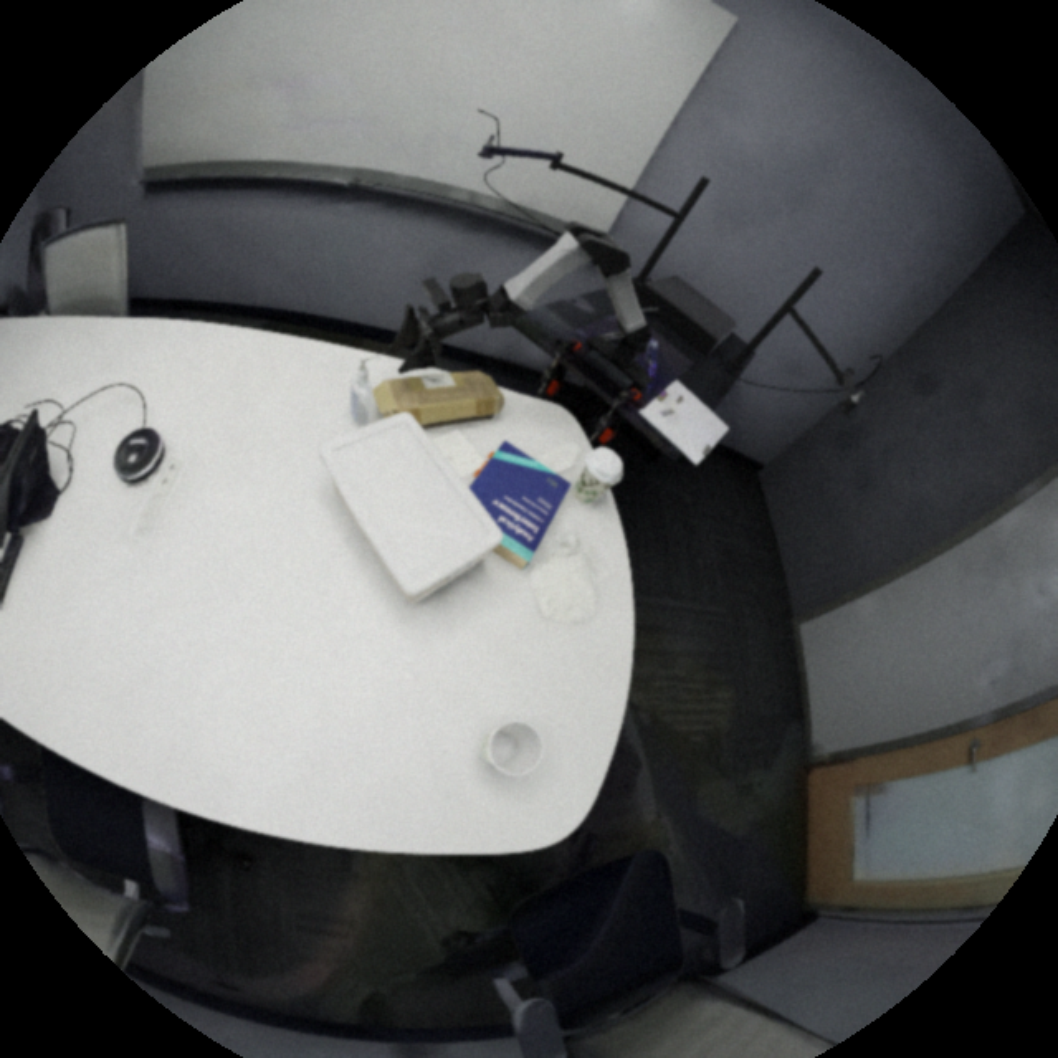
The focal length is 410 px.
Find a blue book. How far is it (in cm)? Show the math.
Location: (521, 491)
Edges: (474, 480), (547, 527)
Size in the image = sqrt((547 - 474)^2 + (527 - 480)^2) = 87 px
True size: about 18.1 cm
Depth = focal length * true size / size in the image = 410 * 18.1 / 87 = 85.3 cm
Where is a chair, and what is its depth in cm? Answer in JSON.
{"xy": [561, 933], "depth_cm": 63.0}
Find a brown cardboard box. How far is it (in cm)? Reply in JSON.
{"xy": [430, 405], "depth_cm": 88.1}
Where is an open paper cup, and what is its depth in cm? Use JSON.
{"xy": [521, 746], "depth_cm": 63.6}
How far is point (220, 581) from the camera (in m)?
0.605
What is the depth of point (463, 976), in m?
0.812
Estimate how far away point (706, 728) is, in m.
1.611
